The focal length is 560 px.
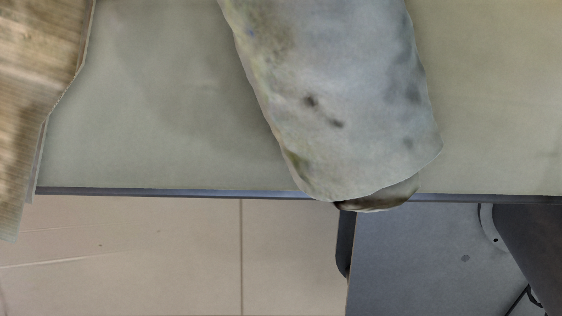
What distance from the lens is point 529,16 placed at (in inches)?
6.29

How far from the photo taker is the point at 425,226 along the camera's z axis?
2.750 feet

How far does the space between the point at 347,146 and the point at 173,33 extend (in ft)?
0.211

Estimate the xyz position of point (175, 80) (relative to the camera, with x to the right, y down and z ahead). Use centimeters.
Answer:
(-3.1, -2.3, 16.8)

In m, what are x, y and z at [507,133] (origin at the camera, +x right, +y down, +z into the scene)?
(0.072, -0.008, 0.178)

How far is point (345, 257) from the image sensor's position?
1.066m

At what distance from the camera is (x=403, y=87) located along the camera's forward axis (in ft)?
0.421

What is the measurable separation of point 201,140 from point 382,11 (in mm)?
78

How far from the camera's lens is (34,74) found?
15.7 cm

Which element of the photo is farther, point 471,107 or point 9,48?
point 471,107

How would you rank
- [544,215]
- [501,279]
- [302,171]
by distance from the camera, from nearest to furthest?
1. [302,171]
2. [544,215]
3. [501,279]

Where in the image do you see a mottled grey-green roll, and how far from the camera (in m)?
(321, 55), 0.121 m

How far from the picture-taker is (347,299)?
2.979ft

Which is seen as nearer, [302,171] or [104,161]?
[302,171]

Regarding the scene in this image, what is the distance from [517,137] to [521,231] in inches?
23.53

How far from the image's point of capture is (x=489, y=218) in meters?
0.818

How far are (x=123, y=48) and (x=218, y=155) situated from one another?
0.144ft

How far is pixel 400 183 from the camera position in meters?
0.142
